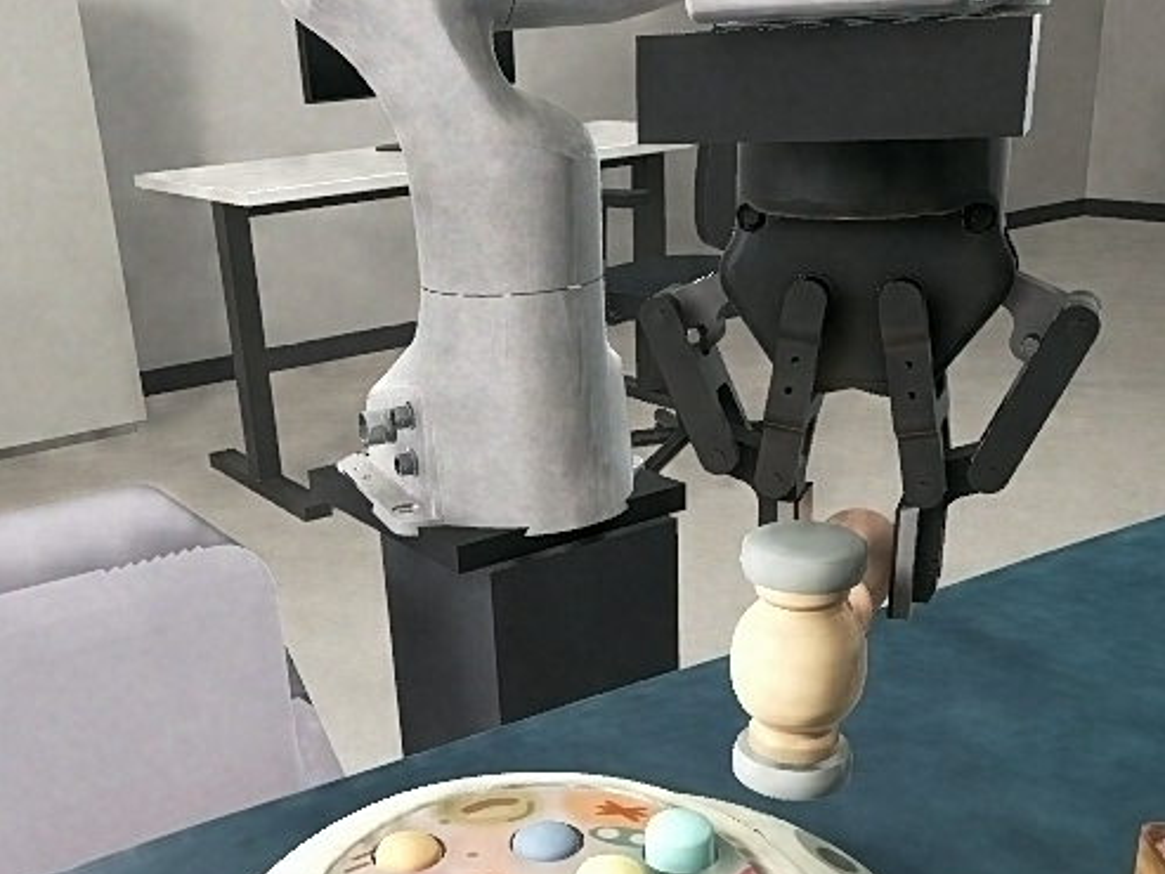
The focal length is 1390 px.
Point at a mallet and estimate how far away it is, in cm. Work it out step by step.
Pixel: (804, 631)
Edges: (791, 800), (819, 522)
Size in pixels = √((819 − 791)² + (800 − 522)²) = 279 px
Real size ≈ 7.6 cm
Depth = focal length × real size ÷ size in pixels = 1390 × 7.6 ÷ 279 = 37.9 cm
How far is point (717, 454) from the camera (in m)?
0.435
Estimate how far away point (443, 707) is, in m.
0.914
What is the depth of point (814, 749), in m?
0.380
